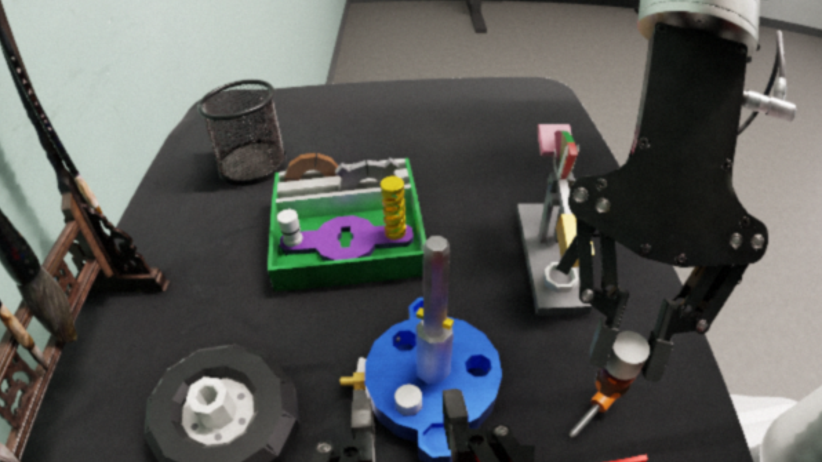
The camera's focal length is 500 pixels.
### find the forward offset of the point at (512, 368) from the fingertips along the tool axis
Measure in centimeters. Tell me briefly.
14.9 cm from the fingertips.

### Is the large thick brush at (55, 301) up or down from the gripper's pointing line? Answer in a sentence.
In the tool frame, the vertical direction toward the large thick brush at (55, 301) is down.

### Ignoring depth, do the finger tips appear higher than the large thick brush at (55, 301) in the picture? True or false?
False.

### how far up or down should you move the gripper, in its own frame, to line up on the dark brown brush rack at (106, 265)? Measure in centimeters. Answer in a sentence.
The up/down move of the end effector in its own frame that lines it up with the dark brown brush rack at (106, 265) is 3.6 cm down.

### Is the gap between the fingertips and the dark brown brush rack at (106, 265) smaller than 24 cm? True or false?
False.

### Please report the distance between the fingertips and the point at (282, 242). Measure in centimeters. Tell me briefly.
Looks like 28.8 cm.

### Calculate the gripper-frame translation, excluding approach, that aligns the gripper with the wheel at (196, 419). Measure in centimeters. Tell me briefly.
14.1 cm to the left and 10.4 cm down.

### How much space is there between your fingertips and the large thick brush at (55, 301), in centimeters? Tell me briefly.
Around 27.5 cm, I'd say.

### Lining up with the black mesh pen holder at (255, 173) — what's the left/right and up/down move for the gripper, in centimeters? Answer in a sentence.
The move is 14.5 cm to the left and 1.0 cm up.

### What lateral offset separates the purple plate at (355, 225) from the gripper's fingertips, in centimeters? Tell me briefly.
Just about 2.6 cm to the left.

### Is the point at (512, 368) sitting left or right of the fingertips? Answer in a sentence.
I'm going with right.

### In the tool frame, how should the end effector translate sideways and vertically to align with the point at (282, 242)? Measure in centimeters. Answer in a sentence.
The in-plane displacement from the gripper axis to the point at (282, 242) amounts to 9.4 cm to the left and 2.6 cm down.

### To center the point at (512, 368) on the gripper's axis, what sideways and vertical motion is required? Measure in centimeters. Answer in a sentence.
The alignment correction needed for the point at (512, 368) in gripper coordinates is 9.6 cm to the right and 8.8 cm down.

